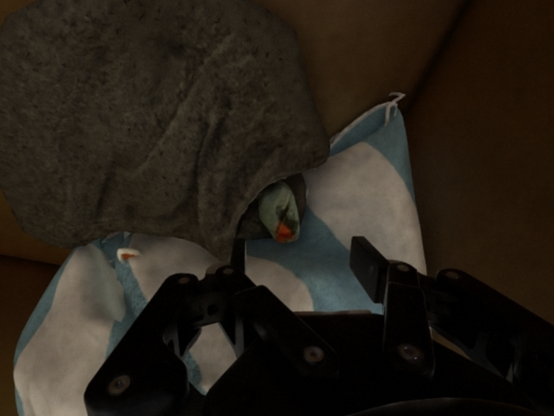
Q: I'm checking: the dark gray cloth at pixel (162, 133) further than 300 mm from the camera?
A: no
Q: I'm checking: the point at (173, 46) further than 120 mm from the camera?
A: yes
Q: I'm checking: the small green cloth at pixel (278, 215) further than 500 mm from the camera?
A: no
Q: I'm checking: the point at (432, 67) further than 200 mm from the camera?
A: yes
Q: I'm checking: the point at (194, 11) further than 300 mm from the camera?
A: no
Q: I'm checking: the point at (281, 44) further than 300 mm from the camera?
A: no
